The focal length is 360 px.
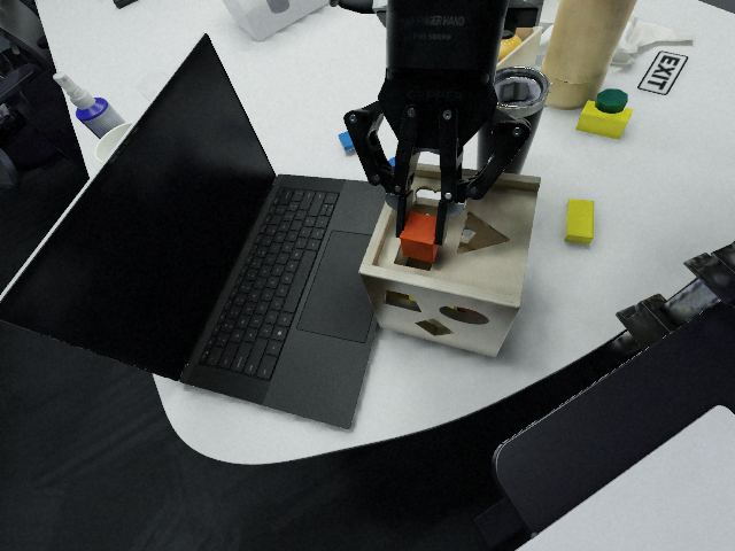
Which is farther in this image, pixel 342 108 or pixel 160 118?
pixel 342 108

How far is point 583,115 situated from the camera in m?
0.521

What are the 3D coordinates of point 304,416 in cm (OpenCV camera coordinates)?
(-6.9, 15.6, 39.9)

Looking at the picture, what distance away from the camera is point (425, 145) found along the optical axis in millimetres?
265

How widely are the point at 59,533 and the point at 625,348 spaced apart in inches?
59.89

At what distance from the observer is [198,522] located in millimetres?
1007

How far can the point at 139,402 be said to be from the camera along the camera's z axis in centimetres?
120.9

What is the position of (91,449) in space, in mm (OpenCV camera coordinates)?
(-893, 562, 1161)

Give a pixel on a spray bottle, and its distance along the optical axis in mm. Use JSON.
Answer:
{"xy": [99, 125], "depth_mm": 556}

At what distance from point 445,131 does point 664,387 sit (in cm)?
22.7

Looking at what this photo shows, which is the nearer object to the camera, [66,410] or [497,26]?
[497,26]

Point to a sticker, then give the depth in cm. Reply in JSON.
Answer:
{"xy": [673, 63], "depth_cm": 57.2}

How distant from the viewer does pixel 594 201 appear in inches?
18.96

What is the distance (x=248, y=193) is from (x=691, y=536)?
0.551 m

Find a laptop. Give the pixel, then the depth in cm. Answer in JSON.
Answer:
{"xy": [173, 207], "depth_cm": 39.6}

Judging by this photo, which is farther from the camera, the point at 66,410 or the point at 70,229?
the point at 66,410

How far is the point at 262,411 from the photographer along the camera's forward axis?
423mm

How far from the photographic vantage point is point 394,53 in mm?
227

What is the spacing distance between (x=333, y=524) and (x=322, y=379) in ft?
2.493

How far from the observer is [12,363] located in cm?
137.6

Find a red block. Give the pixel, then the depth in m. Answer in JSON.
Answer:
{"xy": [424, 239], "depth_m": 0.298}

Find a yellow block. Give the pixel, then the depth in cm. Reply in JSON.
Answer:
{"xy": [583, 225], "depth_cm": 45.0}
